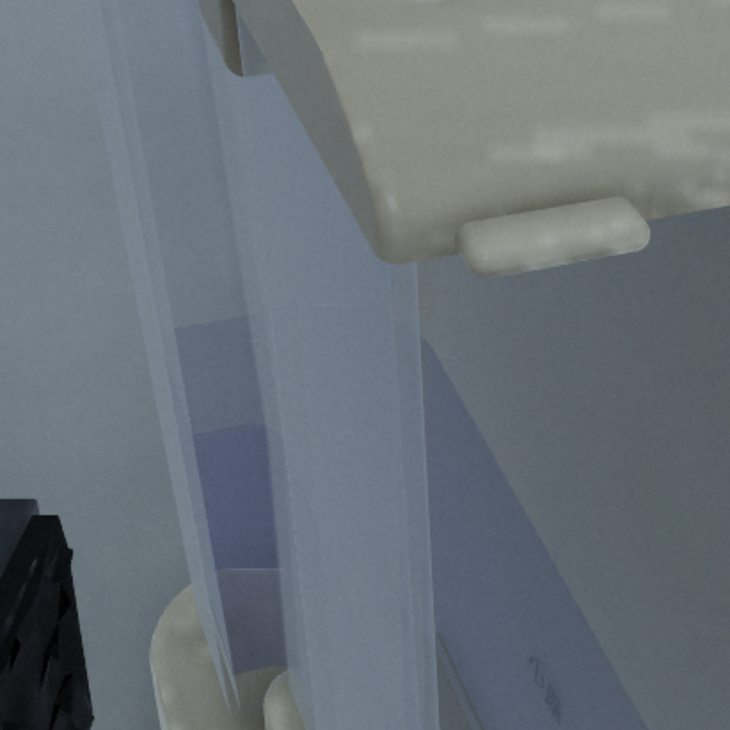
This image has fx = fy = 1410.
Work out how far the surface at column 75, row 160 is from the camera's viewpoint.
Maybe 63.3 cm.
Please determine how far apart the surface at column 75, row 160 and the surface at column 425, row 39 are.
I'd say 56.0 cm.
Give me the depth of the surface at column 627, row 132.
Around 9.0 cm.
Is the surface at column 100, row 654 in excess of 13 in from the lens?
Yes.
